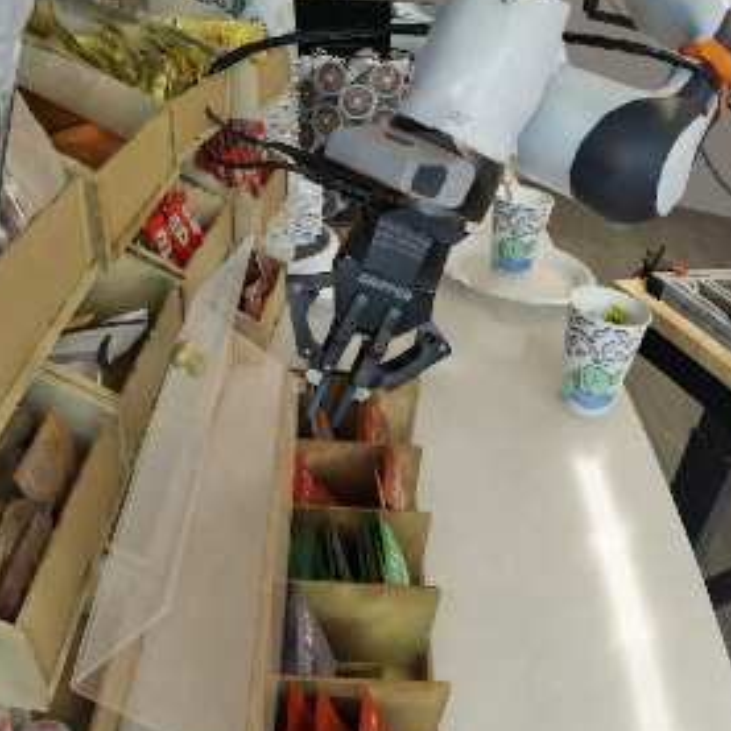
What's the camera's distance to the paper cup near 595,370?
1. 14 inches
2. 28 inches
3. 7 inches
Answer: 2
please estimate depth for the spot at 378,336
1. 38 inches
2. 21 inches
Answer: 2
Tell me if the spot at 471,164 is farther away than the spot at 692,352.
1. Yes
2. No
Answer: 2
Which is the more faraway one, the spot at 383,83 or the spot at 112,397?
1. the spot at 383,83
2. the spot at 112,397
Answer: 1
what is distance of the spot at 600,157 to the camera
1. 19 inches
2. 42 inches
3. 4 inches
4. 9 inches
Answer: 1
